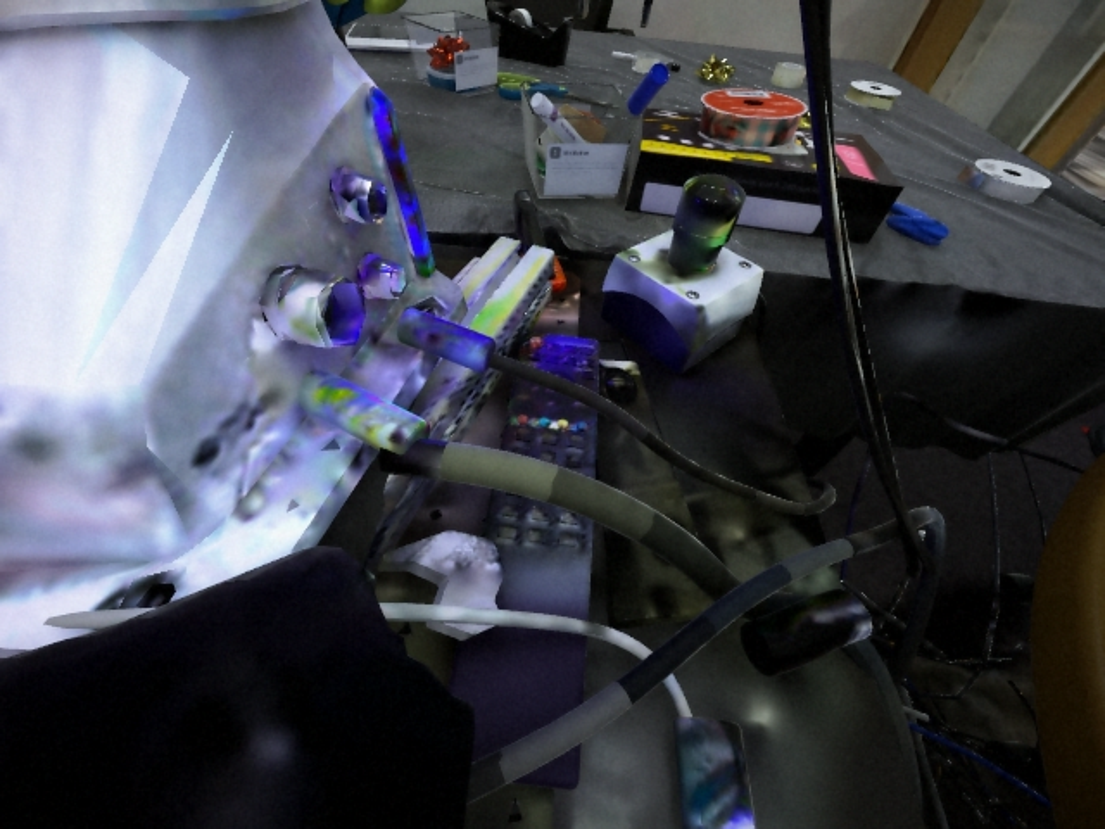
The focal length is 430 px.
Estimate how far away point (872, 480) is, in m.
1.135
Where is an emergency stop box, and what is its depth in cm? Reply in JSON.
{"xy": [669, 316], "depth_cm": 27.6}
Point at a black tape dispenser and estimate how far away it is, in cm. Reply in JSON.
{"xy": [520, 42], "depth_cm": 75.2}
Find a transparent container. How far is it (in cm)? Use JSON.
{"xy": [593, 151], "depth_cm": 41.1}
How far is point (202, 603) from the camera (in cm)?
9.4
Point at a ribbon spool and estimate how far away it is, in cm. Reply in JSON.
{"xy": [755, 107], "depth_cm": 41.1}
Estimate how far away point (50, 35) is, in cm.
8.9
